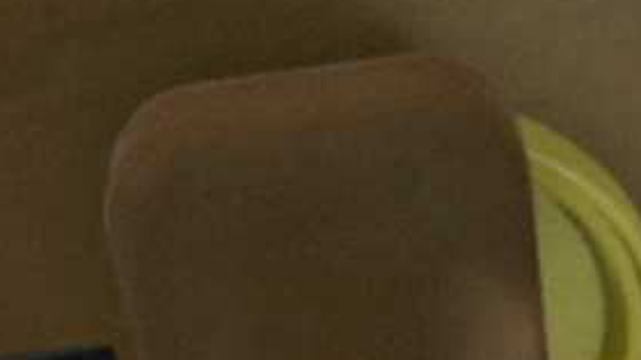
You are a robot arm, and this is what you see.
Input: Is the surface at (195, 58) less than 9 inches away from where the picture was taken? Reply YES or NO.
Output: YES.
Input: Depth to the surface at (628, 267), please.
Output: 7.3 inches.
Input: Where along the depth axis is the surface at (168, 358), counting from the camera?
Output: 6.6 inches.
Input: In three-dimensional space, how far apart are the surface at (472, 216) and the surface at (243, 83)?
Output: 1.0 inches.
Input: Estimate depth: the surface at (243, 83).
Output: 6.5 inches.
